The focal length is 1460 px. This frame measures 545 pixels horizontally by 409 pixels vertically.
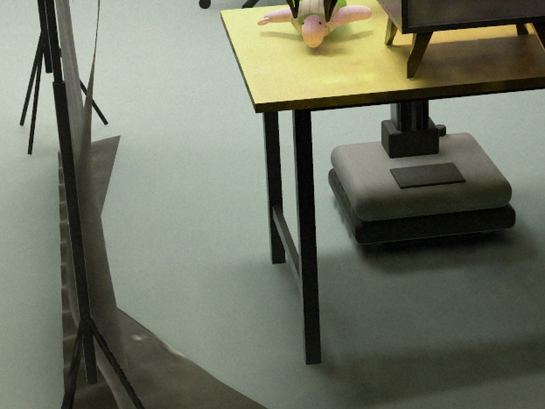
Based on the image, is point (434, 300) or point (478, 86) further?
point (434, 300)

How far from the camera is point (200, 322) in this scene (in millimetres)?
4012

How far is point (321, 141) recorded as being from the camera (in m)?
5.23

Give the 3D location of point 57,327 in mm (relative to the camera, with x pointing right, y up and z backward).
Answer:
(-592, -340, -4025)

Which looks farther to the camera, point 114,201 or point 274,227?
point 114,201

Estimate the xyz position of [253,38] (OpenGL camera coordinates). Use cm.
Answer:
(-5.1, 43.9, -386.6)

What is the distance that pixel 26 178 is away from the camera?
5048mm

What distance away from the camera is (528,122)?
17.399ft

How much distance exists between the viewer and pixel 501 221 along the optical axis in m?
4.35

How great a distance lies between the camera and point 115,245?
4502mm

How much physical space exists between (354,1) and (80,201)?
3.918ft

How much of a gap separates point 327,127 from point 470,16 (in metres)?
1.94

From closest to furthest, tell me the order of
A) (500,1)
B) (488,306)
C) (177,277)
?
1. (500,1)
2. (488,306)
3. (177,277)

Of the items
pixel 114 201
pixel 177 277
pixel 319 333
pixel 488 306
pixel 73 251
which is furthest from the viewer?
pixel 114 201

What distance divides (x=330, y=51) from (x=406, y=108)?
81.5 cm

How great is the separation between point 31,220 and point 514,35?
5.761ft

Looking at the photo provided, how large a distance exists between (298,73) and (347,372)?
77.3 cm

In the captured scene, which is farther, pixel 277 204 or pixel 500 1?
pixel 277 204

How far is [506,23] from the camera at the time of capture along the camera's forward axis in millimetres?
3450

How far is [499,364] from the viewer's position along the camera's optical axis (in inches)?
146.55

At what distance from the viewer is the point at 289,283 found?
4205mm

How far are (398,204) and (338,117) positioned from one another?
120.3cm

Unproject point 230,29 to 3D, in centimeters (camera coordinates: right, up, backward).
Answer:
(-11.3, 47.2, -395.0)
